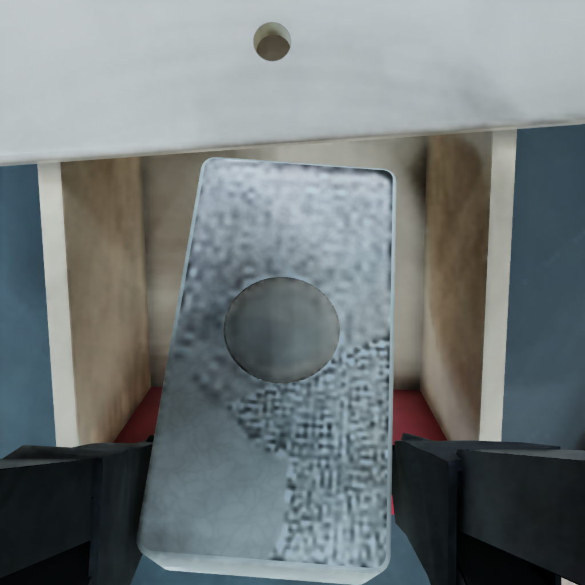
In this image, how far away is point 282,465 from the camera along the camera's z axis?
0.104 metres

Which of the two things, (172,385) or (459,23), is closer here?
(172,385)

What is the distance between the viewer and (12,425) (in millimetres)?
264

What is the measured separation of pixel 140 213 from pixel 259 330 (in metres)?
0.133

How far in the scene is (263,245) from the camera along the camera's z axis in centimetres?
12.1

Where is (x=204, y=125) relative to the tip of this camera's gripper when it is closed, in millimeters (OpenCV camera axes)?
(-14, -63, 23)

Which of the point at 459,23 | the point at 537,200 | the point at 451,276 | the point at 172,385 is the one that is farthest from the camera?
the point at 537,200

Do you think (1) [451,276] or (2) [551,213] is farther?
(2) [551,213]

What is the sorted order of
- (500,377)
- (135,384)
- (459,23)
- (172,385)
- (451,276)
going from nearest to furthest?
(172,385), (459,23), (500,377), (451,276), (135,384)

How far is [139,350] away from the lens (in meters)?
0.232

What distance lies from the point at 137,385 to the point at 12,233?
78mm

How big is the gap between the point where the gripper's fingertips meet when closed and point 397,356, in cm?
13.5

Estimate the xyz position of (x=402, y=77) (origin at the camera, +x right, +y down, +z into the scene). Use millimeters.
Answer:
(22, -44, 141)

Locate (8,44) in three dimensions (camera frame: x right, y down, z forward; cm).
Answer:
(-5.8, -5.0, 14.0)

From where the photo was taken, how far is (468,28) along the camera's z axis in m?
0.140

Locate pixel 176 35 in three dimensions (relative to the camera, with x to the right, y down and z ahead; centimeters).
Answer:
(-2.4, -5.2, 14.0)

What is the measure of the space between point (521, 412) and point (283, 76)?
17.5 cm

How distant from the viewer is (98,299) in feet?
0.608

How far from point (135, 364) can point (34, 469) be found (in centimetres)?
15.6

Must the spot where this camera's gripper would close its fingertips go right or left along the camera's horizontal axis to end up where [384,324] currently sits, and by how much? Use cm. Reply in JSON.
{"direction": "right", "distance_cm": 1.9}

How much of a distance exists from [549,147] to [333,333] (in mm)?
172

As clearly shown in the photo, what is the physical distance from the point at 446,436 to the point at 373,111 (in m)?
0.105

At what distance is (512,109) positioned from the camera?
0.142m

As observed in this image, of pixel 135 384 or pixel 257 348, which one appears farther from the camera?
pixel 135 384

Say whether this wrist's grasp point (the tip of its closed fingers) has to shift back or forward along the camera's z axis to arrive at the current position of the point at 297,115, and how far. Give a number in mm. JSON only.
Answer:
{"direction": "forward", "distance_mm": 23}

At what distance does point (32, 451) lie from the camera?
0.307 ft

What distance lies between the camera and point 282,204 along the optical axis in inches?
4.93
